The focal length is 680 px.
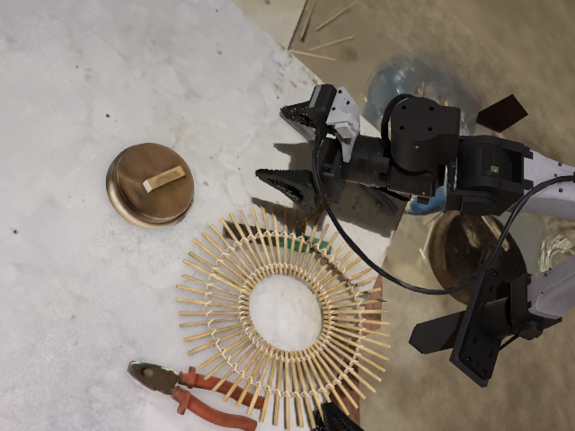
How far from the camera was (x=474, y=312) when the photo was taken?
116.8 centimetres

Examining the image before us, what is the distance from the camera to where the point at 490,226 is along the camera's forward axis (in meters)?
1.478

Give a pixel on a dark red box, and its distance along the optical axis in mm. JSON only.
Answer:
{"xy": [487, 123], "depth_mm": 1606}

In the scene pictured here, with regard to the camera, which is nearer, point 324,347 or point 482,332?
point 324,347

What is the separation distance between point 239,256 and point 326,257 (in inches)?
5.57

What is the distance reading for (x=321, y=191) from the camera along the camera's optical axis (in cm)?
73.2

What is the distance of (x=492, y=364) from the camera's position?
114.5cm

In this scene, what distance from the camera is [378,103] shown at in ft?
4.698

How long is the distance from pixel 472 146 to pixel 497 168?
1.53 inches

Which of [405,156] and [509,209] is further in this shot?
[509,209]

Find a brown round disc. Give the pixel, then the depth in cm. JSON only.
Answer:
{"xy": [139, 180], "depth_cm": 88.2}

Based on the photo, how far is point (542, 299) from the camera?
1011 mm

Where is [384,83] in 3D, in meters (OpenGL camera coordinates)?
(0.208, 0.280, -1.453)

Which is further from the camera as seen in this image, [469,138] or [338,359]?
[338,359]

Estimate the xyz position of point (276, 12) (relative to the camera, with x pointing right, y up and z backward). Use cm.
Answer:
(-2.3, 41.5, -139.1)

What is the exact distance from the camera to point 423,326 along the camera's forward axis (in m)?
1.297

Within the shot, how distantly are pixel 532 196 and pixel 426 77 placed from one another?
870 millimetres

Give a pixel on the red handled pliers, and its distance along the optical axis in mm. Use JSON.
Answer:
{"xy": [156, 381], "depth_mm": 830}

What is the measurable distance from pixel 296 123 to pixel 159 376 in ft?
1.532

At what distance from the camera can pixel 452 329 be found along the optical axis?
121.4 centimetres
